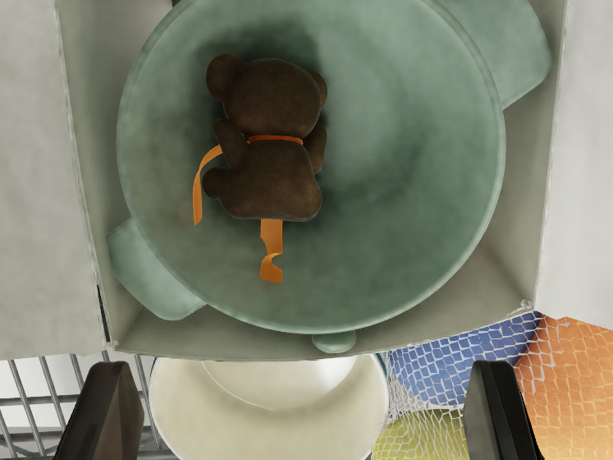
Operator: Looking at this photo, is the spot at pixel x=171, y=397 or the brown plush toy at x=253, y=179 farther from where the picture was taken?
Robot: spot at pixel x=171, y=397
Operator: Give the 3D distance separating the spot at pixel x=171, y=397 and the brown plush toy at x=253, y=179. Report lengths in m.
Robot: 0.187
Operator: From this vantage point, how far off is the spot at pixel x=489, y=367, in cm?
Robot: 11.7
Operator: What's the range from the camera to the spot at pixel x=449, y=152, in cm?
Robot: 21.3
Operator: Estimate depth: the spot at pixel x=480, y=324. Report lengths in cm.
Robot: 19.9
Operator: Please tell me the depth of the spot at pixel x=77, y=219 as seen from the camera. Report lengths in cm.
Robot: 18.5
